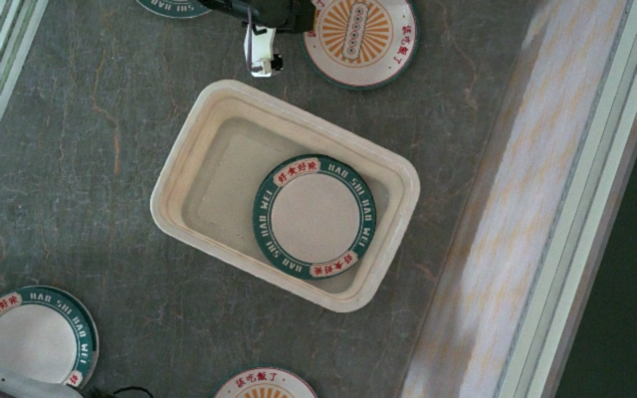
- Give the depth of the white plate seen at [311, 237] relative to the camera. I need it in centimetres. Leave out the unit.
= 193
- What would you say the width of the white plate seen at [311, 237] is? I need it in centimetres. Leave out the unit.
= 18
